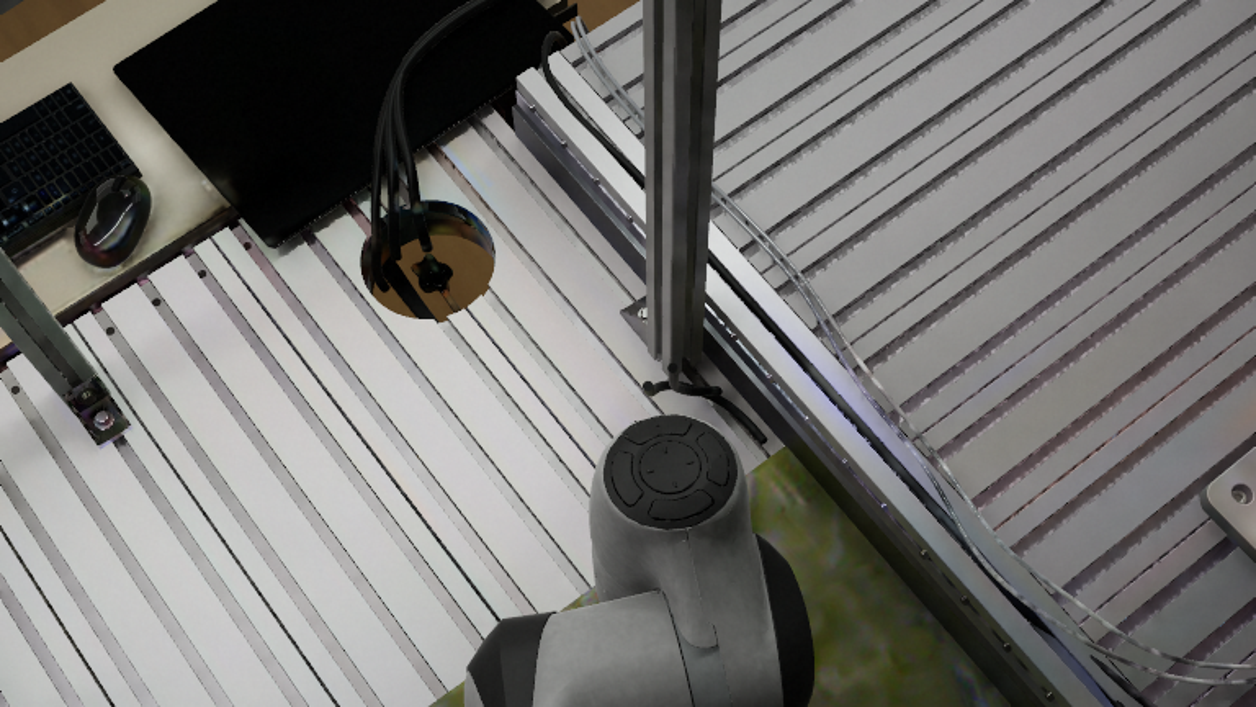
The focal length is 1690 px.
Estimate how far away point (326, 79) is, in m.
1.327
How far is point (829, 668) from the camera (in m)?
1.140
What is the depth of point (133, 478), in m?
1.205
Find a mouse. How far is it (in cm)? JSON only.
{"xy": [108, 203], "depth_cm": 126.8}
